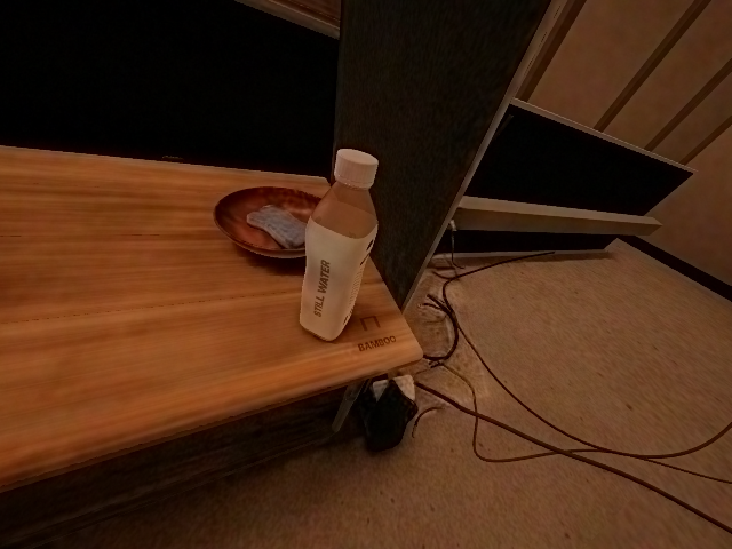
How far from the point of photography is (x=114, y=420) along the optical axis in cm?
18.3

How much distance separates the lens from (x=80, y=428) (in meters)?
0.175

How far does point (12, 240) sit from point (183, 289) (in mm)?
220

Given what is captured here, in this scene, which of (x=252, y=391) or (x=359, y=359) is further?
(x=359, y=359)

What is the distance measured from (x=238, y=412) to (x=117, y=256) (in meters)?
0.280

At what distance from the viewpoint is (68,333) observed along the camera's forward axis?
0.220 meters

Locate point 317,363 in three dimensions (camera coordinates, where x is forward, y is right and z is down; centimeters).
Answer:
(25.8, -5.7, 10.4)

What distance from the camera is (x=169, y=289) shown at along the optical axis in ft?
0.919

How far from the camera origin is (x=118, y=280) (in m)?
0.272

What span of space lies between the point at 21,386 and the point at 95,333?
0.054m

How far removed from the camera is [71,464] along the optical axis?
161mm

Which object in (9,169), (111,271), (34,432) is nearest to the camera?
(34,432)

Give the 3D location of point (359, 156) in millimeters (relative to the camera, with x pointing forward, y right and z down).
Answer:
(164, -5, -89)

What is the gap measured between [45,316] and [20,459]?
0.457ft

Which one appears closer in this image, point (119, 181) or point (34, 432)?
point (34, 432)

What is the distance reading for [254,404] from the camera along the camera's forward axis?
0.703 feet

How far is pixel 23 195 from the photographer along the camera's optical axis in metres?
0.336
